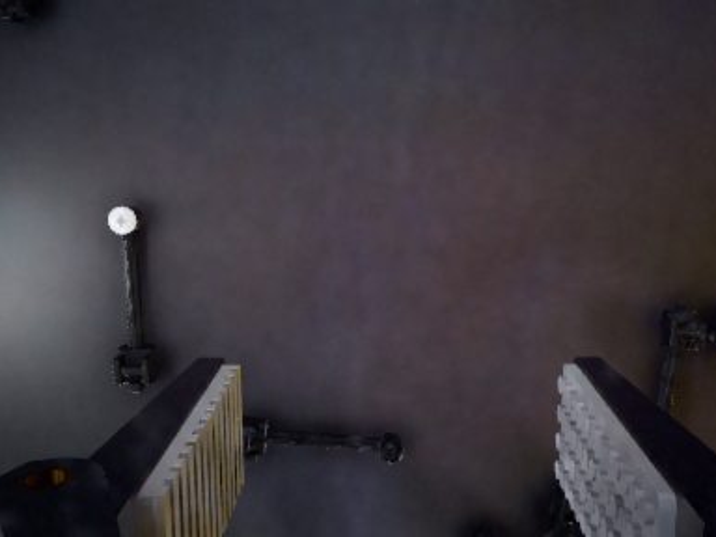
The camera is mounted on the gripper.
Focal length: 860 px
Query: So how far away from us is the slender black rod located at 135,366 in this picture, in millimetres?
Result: 232 mm
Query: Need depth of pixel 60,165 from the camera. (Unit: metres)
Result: 0.231 m
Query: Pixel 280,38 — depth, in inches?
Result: 8.8 in
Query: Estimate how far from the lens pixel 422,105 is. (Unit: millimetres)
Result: 227 mm
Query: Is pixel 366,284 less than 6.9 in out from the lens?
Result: nope
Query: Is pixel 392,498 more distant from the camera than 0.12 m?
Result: yep
